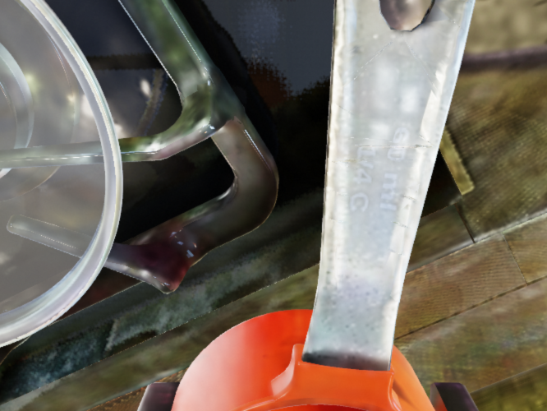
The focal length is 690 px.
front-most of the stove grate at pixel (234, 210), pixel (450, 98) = pixel (450, 98)
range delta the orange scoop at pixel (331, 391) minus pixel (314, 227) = -245 mm
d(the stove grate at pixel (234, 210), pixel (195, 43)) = 75 mm
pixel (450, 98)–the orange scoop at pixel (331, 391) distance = 44 mm
